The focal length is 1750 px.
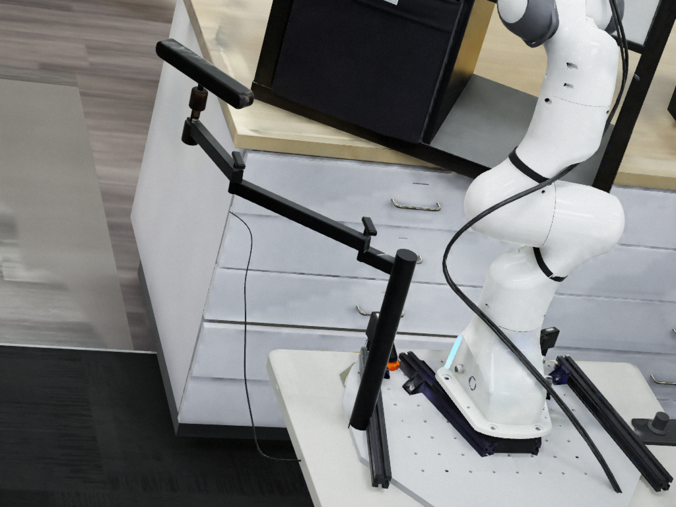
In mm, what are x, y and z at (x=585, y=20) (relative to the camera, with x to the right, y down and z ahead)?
(379, -356, 2674)

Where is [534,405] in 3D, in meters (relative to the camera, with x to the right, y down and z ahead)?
(0.317, 0.244, 2.819)

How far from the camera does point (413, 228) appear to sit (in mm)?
3698

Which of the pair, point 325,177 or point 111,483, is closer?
point 325,177

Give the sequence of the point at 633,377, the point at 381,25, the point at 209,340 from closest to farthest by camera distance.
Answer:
the point at 633,377
the point at 381,25
the point at 209,340

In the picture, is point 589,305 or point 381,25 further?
point 589,305

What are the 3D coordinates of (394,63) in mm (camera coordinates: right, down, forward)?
(111, -373, 3440)

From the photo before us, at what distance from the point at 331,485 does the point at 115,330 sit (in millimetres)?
1689

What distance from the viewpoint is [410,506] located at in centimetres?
269.7

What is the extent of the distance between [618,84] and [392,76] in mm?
870

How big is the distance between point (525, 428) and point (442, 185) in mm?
926

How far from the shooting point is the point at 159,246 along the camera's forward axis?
13.659 feet

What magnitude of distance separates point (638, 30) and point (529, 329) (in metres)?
0.77

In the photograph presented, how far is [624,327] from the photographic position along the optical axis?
398.6 centimetres

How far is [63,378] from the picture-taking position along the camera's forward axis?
4.08 meters

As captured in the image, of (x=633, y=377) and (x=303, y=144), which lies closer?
(x=633, y=377)

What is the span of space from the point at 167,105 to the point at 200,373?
0.75m

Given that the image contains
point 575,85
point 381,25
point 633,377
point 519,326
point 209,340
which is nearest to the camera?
point 575,85

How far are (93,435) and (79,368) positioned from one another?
24.2 cm

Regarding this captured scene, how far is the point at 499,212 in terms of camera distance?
2.70 metres

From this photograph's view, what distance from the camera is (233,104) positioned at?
2791mm

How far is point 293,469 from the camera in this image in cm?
400.7

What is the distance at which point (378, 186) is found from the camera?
11.835 feet
